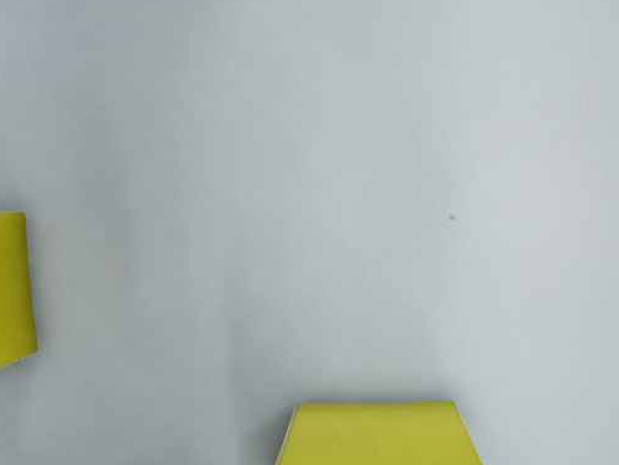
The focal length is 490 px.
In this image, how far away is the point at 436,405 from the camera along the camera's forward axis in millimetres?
138

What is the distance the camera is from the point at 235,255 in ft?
0.479

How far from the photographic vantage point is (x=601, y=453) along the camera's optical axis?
13.8 cm

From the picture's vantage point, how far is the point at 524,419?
14.0 cm

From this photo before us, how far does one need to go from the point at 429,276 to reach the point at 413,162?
1.33 inches

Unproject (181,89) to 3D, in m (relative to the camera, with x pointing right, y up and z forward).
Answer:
(-0.040, 0.044, 0.146)

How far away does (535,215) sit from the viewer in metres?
0.137

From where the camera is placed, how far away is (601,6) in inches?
5.18

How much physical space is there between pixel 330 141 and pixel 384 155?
0.016 metres

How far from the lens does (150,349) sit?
0.150 metres

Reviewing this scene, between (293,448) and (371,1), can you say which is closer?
(293,448)

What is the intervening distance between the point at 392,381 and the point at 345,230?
4.8 centimetres

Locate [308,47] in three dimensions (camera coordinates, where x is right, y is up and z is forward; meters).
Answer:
(-0.001, 0.056, 0.141)

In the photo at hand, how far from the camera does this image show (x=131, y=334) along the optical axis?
0.494 ft

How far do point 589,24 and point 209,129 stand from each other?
128 millimetres

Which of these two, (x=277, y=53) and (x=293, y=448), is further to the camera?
(x=277, y=53)

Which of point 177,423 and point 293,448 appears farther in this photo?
point 177,423

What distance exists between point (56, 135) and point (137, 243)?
0.049m

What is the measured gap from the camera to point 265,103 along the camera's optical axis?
0.143 meters

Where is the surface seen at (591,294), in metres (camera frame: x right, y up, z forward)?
(0.089, -0.020, 0.136)

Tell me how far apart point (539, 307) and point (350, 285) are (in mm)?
59
